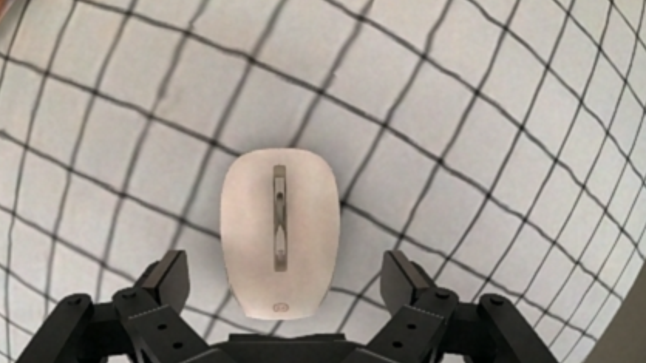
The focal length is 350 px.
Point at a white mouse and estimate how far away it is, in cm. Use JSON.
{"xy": [258, 220], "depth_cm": 16.1}
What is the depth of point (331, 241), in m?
0.17
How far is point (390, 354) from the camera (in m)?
0.07
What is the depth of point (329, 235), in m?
0.17
